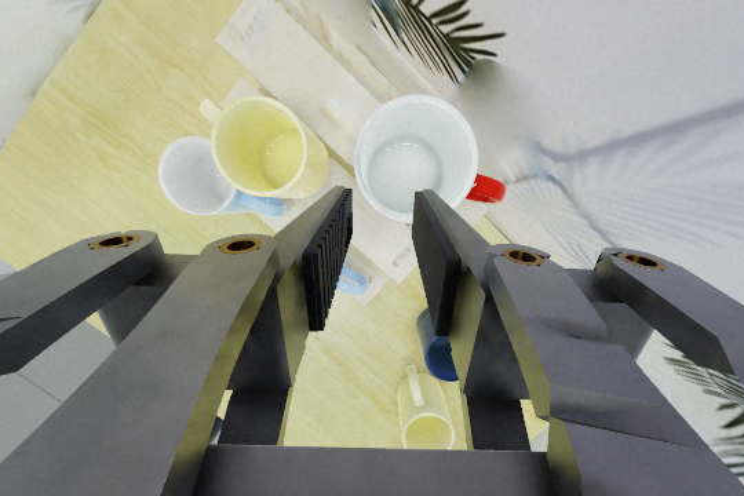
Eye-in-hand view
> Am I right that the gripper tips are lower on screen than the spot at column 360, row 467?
No.
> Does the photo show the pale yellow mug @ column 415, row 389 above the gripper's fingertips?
No.
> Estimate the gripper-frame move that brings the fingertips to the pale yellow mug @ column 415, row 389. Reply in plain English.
In the end effector's own frame, reaching the pale yellow mug @ column 415, row 389 takes a move of 4.7 cm to the right, 32.9 cm down and 16.9 cm forward.
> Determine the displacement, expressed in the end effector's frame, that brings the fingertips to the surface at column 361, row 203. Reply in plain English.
The TCP reaches the surface at column 361, row 203 after a tool-frame translation of 2.8 cm to the left, 5.1 cm down and 20.9 cm forward.
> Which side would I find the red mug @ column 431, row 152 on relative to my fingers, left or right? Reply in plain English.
Looks like right.
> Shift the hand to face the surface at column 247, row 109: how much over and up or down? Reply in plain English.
11.6 cm to the left and 4.7 cm up to line up with the surface at column 247, row 109.
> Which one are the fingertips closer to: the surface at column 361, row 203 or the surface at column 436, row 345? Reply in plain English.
It would be the surface at column 361, row 203.
